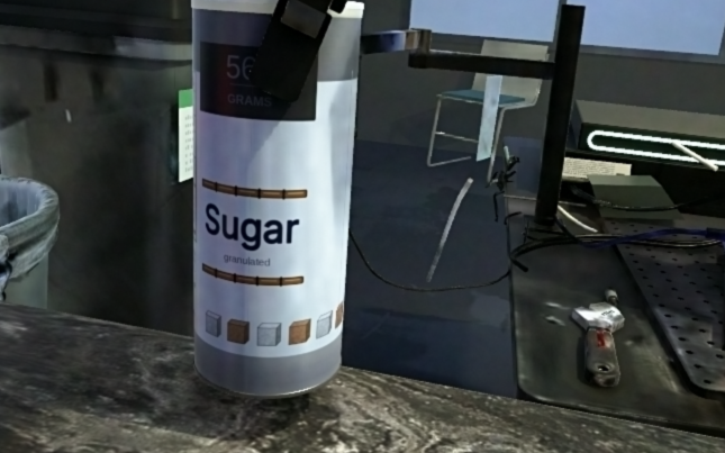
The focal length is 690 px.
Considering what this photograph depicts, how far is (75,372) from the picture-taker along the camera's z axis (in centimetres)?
37.8

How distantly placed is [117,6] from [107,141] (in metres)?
0.267

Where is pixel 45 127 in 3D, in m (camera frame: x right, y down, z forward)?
(-0.658, -0.205, 1.419)

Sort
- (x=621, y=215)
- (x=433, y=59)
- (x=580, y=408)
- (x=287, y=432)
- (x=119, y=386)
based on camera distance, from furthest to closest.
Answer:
1. (x=621, y=215)
2. (x=433, y=59)
3. (x=580, y=408)
4. (x=119, y=386)
5. (x=287, y=432)

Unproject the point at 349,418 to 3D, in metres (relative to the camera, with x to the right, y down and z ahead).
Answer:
(-0.007, 0.098, 0.356)

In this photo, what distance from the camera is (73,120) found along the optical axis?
1396mm

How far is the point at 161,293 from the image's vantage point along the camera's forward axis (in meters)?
1.484

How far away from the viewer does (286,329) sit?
0.313 metres

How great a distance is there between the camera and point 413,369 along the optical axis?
204.3cm

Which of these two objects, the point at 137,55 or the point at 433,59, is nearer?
the point at 433,59

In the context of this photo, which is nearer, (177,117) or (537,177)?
(537,177)

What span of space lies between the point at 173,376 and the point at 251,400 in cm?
5.0

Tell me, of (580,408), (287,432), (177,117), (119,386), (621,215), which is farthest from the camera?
(177,117)

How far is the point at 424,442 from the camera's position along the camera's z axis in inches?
13.45

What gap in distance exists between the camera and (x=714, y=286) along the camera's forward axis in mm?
784

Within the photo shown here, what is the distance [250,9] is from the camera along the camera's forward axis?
0.269 metres

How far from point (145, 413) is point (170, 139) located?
108.3 cm

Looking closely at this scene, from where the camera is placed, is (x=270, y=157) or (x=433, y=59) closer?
(x=270, y=157)

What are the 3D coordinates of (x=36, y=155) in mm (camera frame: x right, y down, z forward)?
(-690, -150, 1447)

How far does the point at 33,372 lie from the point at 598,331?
1.566ft

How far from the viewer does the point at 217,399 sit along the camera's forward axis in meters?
0.363

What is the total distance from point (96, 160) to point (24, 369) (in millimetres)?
1120

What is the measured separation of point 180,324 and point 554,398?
1.121 m
